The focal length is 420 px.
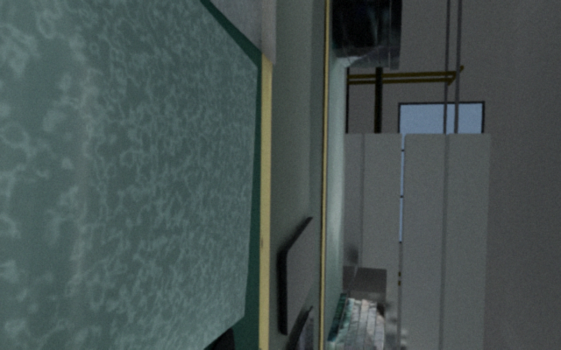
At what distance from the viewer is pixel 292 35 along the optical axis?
579 mm

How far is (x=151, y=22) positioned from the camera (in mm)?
212

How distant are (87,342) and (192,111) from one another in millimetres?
134

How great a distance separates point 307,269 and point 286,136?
0.737 feet

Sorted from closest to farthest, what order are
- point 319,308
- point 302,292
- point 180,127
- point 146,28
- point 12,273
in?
1. point 12,273
2. point 146,28
3. point 180,127
4. point 302,292
5. point 319,308

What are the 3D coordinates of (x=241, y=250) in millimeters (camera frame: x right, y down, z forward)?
(-31, 61, 336)

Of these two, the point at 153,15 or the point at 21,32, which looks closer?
the point at 21,32

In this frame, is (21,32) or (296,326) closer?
(21,32)

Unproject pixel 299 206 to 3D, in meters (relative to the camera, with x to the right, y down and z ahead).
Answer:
(0.029, 0.050, 0.652)

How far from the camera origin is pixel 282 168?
544 millimetres

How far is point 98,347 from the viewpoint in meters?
0.171

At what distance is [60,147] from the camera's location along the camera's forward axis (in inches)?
5.89

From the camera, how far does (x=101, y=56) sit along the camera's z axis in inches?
6.63

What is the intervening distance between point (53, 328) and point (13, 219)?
4.3 cm

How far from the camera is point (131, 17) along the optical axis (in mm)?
196

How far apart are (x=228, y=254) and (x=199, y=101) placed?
117mm

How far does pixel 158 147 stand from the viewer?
211 millimetres

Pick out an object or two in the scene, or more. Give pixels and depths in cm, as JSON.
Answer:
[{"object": "tablet", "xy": [294, 257], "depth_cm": 56.5}, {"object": "black phone", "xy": [303, 337], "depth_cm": 63.6}]
